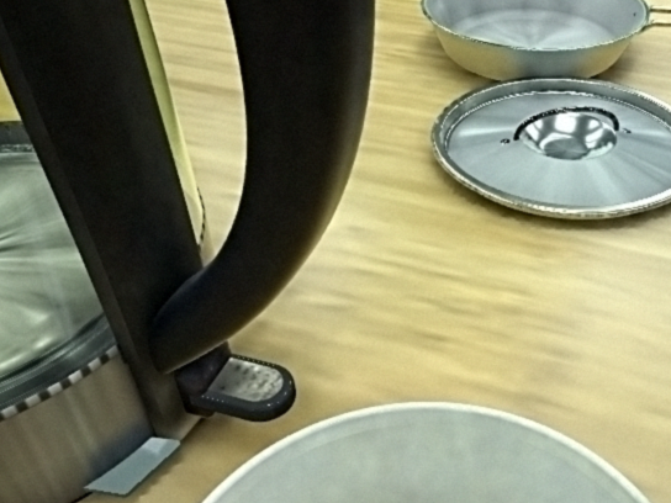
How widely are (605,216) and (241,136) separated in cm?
17.2

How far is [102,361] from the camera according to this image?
0.641 ft

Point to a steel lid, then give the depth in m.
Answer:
[528,157], 0.320 m

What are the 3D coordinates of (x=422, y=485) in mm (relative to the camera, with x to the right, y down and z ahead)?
(15, 41, 129)

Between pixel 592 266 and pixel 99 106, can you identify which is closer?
pixel 99 106

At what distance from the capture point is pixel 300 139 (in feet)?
0.460

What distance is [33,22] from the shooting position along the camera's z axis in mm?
152

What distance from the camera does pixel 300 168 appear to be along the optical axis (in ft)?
0.475

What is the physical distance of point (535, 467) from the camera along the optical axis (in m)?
0.117

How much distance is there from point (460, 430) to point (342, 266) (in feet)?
0.543

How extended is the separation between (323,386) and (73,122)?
10.9 cm

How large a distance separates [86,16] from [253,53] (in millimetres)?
47

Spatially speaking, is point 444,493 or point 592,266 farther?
point 592,266

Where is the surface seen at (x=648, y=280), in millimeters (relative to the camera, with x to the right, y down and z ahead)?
(113, 10, 262)

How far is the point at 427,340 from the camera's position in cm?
24.8

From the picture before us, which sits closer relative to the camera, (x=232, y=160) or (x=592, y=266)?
(x=592, y=266)

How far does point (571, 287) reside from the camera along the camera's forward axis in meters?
0.263

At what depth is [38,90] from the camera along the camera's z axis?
0.514 ft
